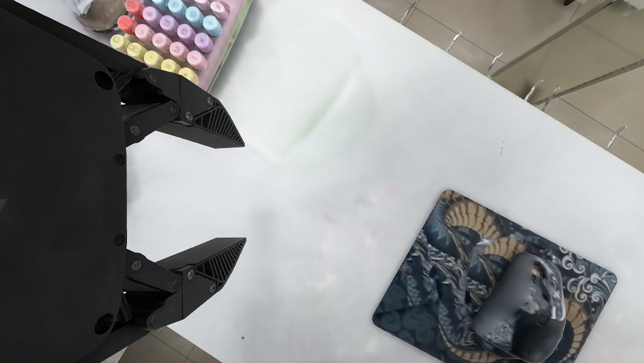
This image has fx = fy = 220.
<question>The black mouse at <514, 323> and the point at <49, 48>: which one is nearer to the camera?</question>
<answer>point at <49, 48></answer>
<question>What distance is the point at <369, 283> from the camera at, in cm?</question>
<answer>26.4</answer>
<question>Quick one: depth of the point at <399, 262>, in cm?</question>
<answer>26.3</answer>
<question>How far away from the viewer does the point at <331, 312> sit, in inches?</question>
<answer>10.4</answer>
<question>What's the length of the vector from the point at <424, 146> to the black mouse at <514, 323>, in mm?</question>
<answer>208</answer>
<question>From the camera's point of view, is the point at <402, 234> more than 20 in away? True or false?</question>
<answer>False</answer>
